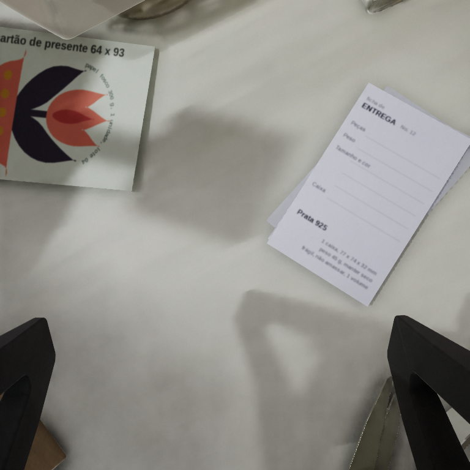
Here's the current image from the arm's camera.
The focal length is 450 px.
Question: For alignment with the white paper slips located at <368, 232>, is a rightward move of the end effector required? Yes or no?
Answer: yes

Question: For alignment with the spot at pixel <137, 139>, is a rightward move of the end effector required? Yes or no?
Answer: no

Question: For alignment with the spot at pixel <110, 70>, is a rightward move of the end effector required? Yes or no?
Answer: no

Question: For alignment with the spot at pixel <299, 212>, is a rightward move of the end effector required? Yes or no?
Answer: yes

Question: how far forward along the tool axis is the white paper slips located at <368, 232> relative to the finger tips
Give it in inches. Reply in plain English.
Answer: Along the tool axis, the white paper slips located at <368, 232> sits beyond the tool tip by 3 inches.

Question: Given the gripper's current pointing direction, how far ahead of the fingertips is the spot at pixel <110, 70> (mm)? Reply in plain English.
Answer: Along the tool axis, the spot at pixel <110, 70> sits beyond the tool tip by 119 millimeters.

